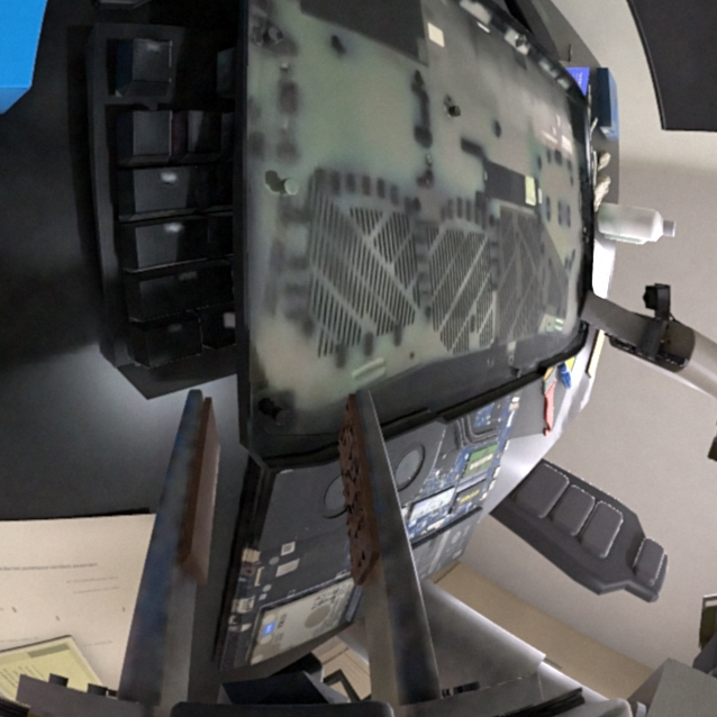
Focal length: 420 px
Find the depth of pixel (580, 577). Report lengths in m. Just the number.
1.172

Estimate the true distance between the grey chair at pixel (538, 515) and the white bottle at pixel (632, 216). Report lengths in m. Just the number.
1.133

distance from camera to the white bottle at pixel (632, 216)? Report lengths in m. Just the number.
0.577

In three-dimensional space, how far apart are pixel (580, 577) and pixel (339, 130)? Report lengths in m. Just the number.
1.526

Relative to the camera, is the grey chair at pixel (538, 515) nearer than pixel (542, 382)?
No.

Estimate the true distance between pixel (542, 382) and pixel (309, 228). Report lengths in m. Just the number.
0.488

